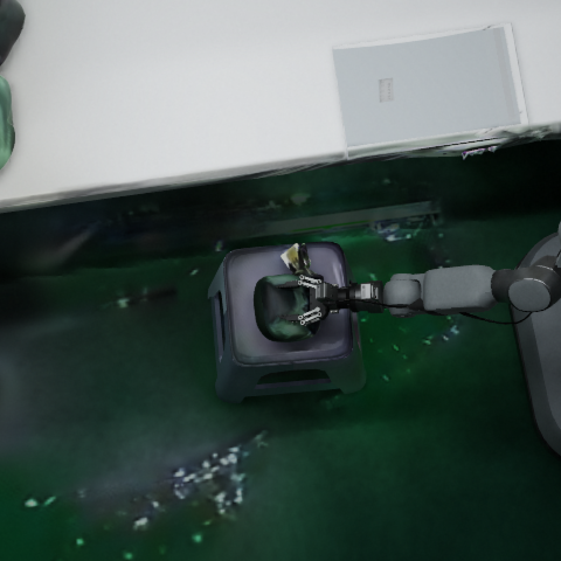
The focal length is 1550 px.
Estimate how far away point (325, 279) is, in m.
3.72
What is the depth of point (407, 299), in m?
3.49
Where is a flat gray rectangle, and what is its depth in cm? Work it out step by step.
Position in the image: (449, 102)
Endpoints: (420, 39), (433, 135)
Size in pixels = sqrt((433 - 420)**2 + (135 - 39)**2) = 97 px
True size ~ 23.2 cm
Distance = focal length * true size / size in pixels = 1550 * 23.2 / 97 = 370.7 cm
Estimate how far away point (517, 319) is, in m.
4.02
